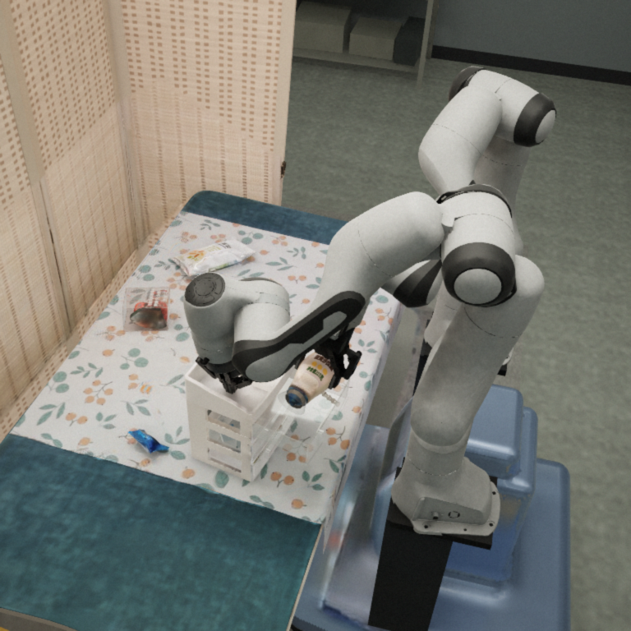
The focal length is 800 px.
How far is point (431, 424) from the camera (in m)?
1.343
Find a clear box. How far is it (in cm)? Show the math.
Pixel: (149, 306)
Opposite edges: (122, 309), (169, 308)
Span in the image = sqrt((169 - 122)**2 + (309 - 308)**2) = 47 px
True span ~ 11.5 cm
Distance = focal length * true span / span in the image = 800 * 11.5 / 47 = 195.7 cm
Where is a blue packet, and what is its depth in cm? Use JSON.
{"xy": [149, 443], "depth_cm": 170.5}
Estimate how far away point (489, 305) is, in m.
1.178
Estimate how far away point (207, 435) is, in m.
1.652
